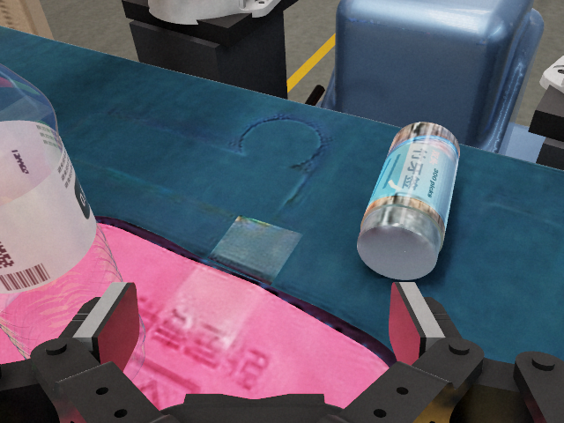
the spot at pixel (420, 306) depth (from camera): 15.5 cm
lens-to-spot at pixel (537, 385) distance: 11.7 cm
distance camera to the spot at pixel (261, 128): 47.8 cm
the spot at pixel (536, 376) observed depth: 12.0 cm
lens-to-spot at pixel (426, 40) distance: 58.4 cm
depth of the spot at pixel (108, 215): 40.6 cm
